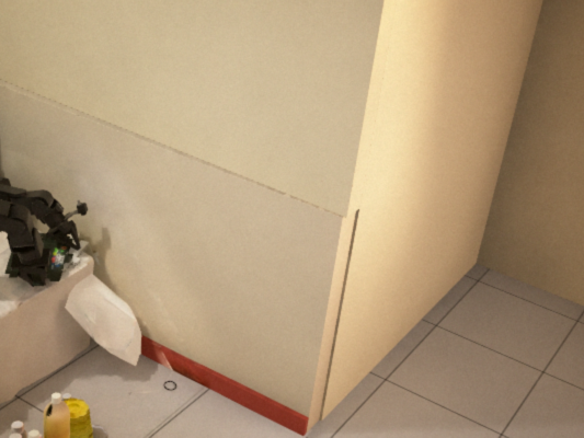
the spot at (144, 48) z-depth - 8.3 feet
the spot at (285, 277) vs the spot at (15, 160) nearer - The spot at (285, 277)
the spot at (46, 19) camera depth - 8.8 feet
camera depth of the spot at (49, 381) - 9.1 feet
